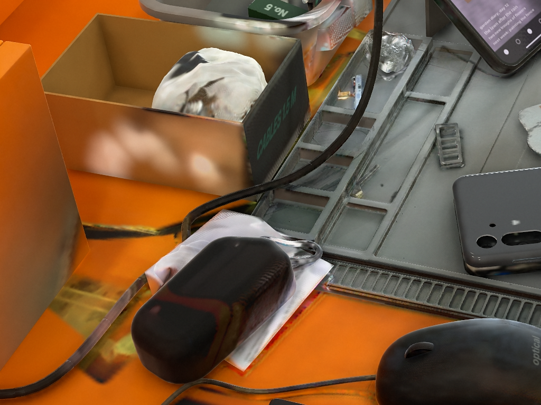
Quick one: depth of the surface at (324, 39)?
95.0 cm

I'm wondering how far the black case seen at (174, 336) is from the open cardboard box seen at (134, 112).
17.6 cm

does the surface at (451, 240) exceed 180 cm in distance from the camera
Nope

